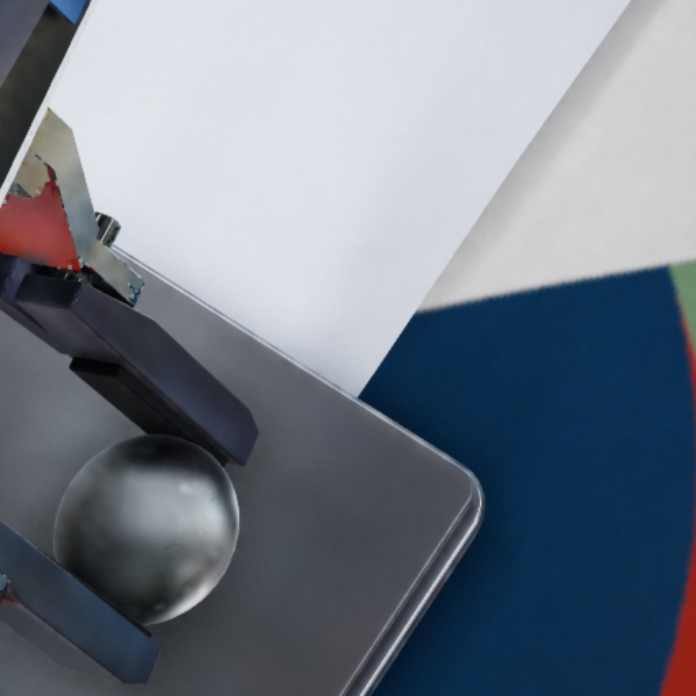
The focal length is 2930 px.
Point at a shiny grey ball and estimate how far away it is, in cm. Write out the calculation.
Location: (147, 551)
Edges: (81, 469), (222, 574)
Apparent span = √((222 - 81)² + (574 - 469)²) = 176 px
Physical span ≈ 3.1 cm
Depth = focal length × physical span / apparent span = 2930 × 3.1 / 176 = 51.6 cm
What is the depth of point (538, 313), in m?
0.57
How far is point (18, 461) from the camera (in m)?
0.54
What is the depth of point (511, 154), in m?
0.58
